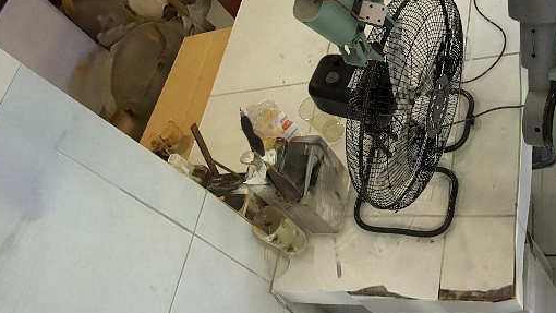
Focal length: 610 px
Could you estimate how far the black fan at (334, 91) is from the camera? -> 1.12 metres from the camera.
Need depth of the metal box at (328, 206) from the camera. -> 1.33 metres or so.
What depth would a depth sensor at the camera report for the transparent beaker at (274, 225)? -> Looks like 1.41 metres.
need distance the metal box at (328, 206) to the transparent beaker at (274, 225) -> It's about 0.15 metres.
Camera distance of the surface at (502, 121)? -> It's about 1.29 metres away.
